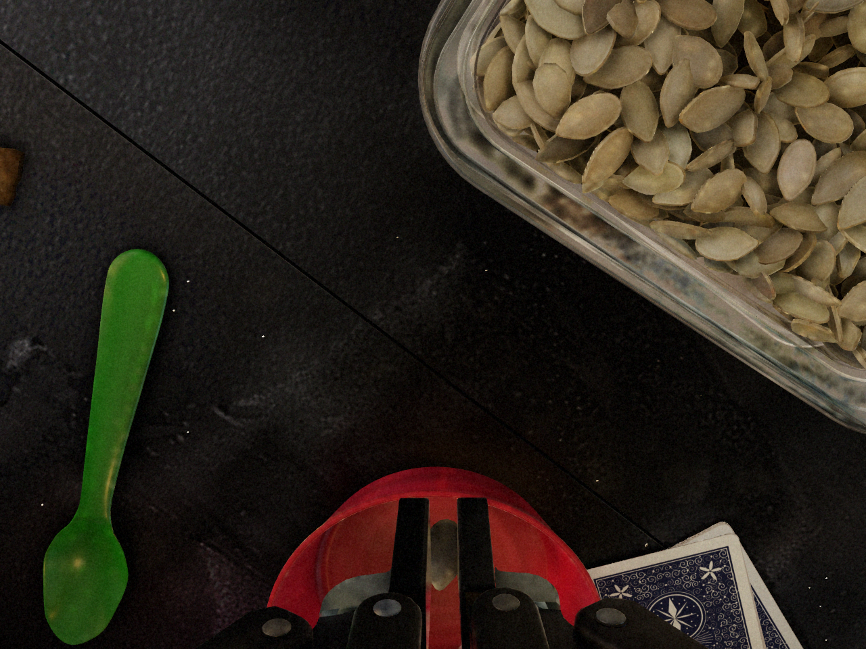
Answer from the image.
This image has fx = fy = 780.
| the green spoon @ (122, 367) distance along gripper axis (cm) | 11.0 |
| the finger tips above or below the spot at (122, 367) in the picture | below |
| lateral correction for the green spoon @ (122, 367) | left |
